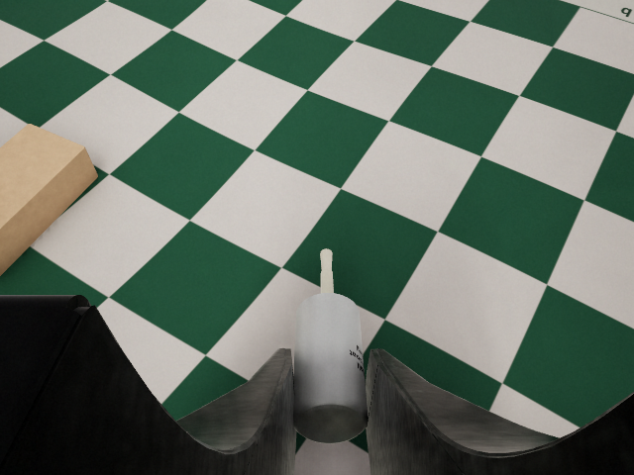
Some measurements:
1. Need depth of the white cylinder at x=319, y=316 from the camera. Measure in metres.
0.130 metres
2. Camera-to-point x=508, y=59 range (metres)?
0.237 metres
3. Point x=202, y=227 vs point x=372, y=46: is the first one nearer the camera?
Yes
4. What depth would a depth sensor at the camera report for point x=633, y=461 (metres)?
0.029 metres
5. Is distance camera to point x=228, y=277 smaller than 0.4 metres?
Yes
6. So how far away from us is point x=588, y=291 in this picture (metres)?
0.173 metres
